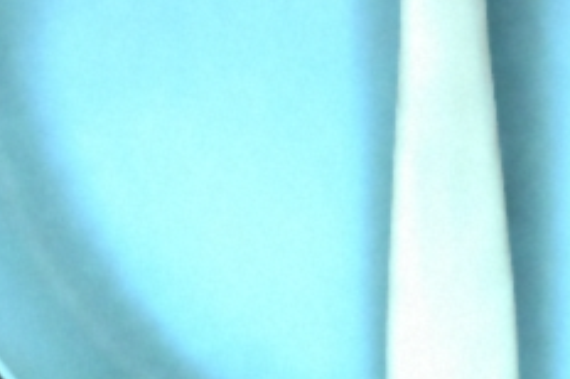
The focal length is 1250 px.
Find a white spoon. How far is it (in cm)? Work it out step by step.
Position in the image: (450, 121)
Edges: (393, 201), (506, 201)
Span in the image = 506 - 393 = 113 px
Real span: about 1.8 cm
Depth = focal length * real span / span in the image = 1250 * 1.8 / 113 = 19.9 cm
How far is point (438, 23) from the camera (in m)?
0.192
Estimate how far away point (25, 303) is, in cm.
20.6
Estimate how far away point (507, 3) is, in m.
0.204
